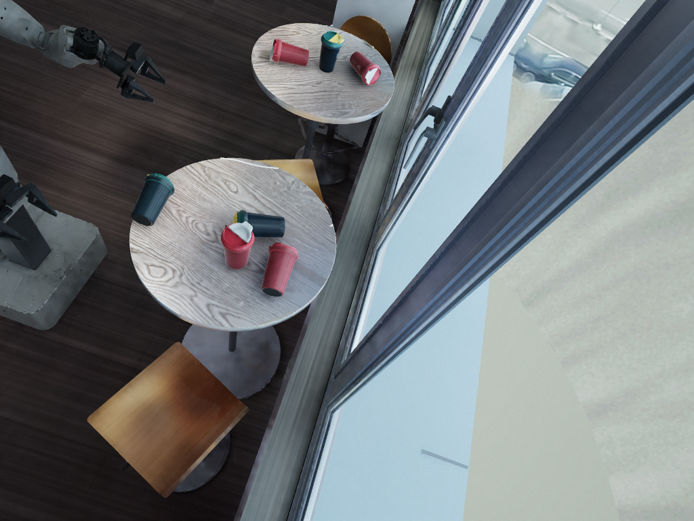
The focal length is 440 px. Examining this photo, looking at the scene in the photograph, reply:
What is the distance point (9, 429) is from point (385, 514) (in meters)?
1.63

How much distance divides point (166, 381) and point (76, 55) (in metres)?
1.04

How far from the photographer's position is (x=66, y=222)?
209.4cm

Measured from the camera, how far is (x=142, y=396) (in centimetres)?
144.2

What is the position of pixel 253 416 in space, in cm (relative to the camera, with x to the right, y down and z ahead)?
(-44.3, 73.7, 208.3)

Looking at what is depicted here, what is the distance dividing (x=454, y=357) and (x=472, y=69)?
0.94 m

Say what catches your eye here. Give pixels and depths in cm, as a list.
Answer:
- red cup [276, 260]: 122.9 cm
- stool [196, 418]: 143.6 cm
- dark blue cup [156, 193]: 124.6 cm

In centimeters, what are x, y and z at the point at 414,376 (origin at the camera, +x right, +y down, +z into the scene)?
(22.2, 38.2, 145.2)

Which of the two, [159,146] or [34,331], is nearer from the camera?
[34,331]

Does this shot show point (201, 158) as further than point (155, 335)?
Yes

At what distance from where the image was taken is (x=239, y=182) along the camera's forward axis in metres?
1.42

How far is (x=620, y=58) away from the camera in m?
0.37

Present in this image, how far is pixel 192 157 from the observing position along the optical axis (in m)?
2.76

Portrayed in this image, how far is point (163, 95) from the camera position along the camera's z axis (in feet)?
9.71

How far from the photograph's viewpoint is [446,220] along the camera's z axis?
1833 mm

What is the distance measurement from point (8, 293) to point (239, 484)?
128.3cm

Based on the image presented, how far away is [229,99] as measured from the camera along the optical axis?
3.09 m

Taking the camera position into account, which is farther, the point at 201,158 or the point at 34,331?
the point at 201,158
